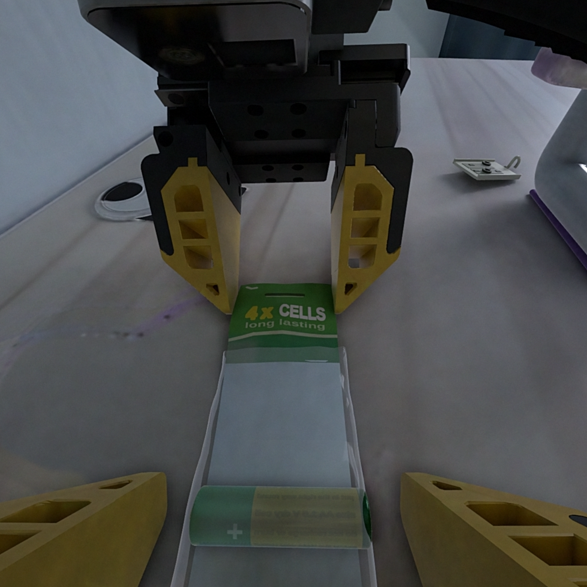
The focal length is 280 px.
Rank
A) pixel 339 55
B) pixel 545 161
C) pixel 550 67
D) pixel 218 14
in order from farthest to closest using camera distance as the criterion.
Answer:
pixel 545 161 → pixel 550 67 → pixel 339 55 → pixel 218 14

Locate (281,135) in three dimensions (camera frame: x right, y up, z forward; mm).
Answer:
(-5, 68, 121)

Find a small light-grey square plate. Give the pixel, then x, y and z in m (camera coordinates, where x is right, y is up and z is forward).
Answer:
(478,170), at (0.146, 0.097, 0.220)

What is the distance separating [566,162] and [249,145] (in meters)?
0.20

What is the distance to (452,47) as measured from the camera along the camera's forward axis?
0.84 meters

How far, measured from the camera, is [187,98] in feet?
0.37

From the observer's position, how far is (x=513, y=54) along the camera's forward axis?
797 millimetres

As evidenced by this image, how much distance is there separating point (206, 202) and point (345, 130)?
6.1cm

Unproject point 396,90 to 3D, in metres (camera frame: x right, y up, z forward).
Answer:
(0.037, 0.073, 0.100)

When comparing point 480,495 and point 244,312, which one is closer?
point 480,495

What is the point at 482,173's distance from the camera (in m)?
0.22

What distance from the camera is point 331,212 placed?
15.9 centimetres

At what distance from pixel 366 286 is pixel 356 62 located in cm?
8.4

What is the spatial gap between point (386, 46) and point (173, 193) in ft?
0.32

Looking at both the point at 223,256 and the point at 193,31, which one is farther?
the point at 223,256

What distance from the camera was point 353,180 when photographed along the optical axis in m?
0.11

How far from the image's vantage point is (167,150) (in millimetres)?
107

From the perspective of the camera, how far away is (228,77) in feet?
0.27
